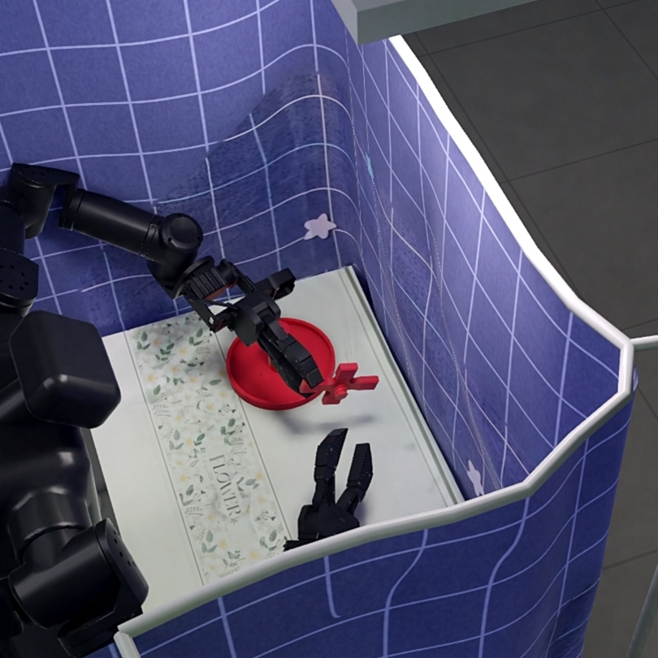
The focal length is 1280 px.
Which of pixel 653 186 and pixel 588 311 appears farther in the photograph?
pixel 653 186

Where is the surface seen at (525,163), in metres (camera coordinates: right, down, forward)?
(0.563, -0.475, 3.686)

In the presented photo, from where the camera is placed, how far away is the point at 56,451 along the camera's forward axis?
63.40 inches

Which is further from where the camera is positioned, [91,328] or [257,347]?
[257,347]

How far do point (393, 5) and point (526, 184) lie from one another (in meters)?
2.449

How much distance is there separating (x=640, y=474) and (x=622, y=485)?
0.055 metres

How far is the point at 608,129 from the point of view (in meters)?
3.763

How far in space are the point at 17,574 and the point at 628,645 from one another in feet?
5.333

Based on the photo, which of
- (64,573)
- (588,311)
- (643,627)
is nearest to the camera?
(588,311)

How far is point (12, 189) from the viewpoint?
204.1 cm

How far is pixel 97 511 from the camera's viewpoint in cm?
171.0

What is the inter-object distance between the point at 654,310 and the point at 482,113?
86.8cm

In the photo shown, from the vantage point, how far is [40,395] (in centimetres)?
155.2

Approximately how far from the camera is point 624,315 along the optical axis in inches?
130.77

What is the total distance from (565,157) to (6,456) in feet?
8.031

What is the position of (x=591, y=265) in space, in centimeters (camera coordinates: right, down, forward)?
(70.4, -17.1, 343.4)

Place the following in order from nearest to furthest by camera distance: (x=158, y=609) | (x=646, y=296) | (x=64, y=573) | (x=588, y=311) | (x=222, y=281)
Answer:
1. (x=158, y=609)
2. (x=588, y=311)
3. (x=64, y=573)
4. (x=222, y=281)
5. (x=646, y=296)

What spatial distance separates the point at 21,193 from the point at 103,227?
0.146 metres

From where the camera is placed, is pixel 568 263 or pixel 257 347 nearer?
pixel 257 347

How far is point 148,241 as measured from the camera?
2.124m

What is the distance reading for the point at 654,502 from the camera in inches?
116.88

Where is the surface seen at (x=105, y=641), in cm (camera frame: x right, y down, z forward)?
(-26.8, 37.4, 153.1)

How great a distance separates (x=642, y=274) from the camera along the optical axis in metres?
3.406
